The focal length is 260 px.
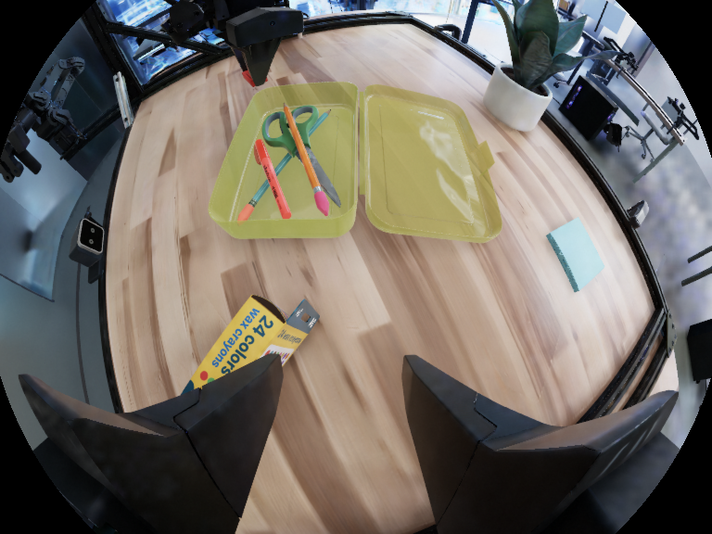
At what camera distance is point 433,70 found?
14.00 inches

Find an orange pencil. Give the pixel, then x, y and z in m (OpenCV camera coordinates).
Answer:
(315, 186), at (-0.036, -0.071, 0.218)

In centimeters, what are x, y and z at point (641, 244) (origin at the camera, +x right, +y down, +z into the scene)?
(44.8, -3.6, 22.0)

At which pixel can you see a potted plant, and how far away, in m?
(506, 88), 0.255 m

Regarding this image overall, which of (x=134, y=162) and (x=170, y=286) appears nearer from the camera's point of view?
(x=170, y=286)

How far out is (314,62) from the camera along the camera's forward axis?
0.362 metres

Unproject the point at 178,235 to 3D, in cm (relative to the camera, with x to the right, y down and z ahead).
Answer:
(-20.0, -3.5, 23.9)

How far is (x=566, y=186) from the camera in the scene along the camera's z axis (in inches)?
10.63

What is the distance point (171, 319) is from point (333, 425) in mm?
186

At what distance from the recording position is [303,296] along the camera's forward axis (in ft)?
0.716

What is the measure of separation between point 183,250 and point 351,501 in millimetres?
295

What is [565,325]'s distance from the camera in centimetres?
20.6

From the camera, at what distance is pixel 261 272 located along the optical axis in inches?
8.88

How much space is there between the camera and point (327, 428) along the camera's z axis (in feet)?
0.591

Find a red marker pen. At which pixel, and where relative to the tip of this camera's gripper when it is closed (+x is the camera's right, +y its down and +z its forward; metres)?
(277, 188), offset (-0.069, -0.111, 0.142)

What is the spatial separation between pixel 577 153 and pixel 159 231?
2.061 feet

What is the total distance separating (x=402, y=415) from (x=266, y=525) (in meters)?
0.175

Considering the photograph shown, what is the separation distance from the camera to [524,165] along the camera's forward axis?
0.911 feet

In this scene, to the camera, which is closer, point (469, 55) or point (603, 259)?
point (603, 259)

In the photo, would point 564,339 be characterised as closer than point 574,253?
Yes
